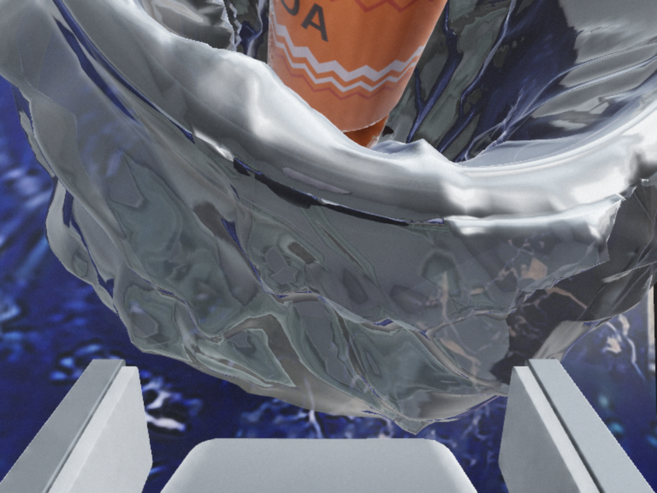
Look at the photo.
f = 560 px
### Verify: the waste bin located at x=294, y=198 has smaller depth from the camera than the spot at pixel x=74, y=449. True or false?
False

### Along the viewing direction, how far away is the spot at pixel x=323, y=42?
Approx. 0.196 meters

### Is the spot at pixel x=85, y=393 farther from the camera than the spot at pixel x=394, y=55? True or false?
False

